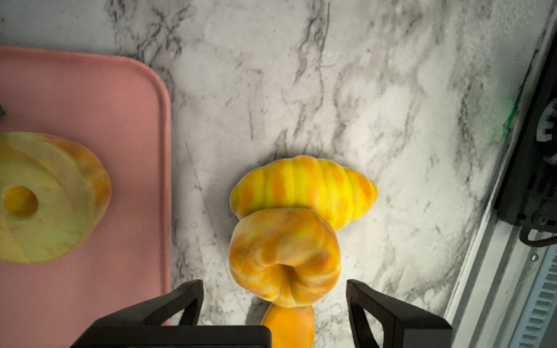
Measure the straight-line distance from the spot at pixel (323, 30) to the pumpkin shaped bread located at (303, 260). In centimeters, please. About 18.8 cm.
Relative to the camera, is the spot at pixel (465, 153) farther off than the pumpkin shaped bread located at (303, 260)? Yes.
Is the gap between the camera and the spot at pixel (408, 238) smaller than 60 cm? Yes.
Judge whether the spot at pixel (56, 190) lies more than 11 cm away from the camera. Yes.
How far away does the spot at pixel (422, 222) sit from the point where this was shot (centimeters)? About 27.3 cm.
Compute the depth of the spot at pixel (251, 276) in camera coordinates. In centimeters, please. About 20.6 cm.
What distance is the spot at pixel (109, 257) from the camera at (centimeters)? About 24.2 cm.
Distance of the spot at pixel (109, 257) relative to the spot at pixel (422, 222) (centimeters)? About 29.7 cm.
